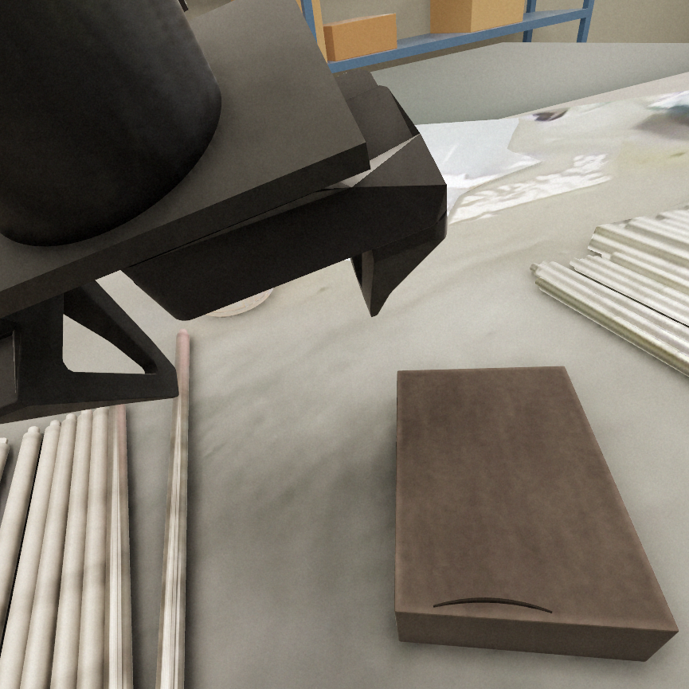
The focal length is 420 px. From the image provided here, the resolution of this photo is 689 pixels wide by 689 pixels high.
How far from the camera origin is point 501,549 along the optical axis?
12.1 cm

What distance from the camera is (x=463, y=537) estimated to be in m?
0.125

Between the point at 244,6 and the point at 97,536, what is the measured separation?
0.180 meters

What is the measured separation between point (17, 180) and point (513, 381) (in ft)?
0.541

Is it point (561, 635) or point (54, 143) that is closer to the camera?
point (54, 143)

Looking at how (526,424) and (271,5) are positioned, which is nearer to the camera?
(271,5)

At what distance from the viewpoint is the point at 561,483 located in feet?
0.442

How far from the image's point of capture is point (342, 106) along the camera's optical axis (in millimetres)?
81

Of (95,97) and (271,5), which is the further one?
(271,5)

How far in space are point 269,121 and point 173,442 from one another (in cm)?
15.5

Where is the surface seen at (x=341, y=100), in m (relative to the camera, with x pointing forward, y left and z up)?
(0.082, 0.001, 0.046)

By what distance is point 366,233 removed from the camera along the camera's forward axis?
9.7 centimetres

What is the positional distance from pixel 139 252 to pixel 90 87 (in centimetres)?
2.7

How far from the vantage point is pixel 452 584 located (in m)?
0.115

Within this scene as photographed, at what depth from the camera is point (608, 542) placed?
0.118 metres

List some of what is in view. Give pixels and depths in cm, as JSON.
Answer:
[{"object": "dark brown block", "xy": [511, 463], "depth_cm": 14.3}, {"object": "steel rod", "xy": [166, 674], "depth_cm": 12.0}]

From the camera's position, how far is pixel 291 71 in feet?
0.295

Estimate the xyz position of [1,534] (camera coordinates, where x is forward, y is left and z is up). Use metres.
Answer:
(0.165, 0.139, -0.077)
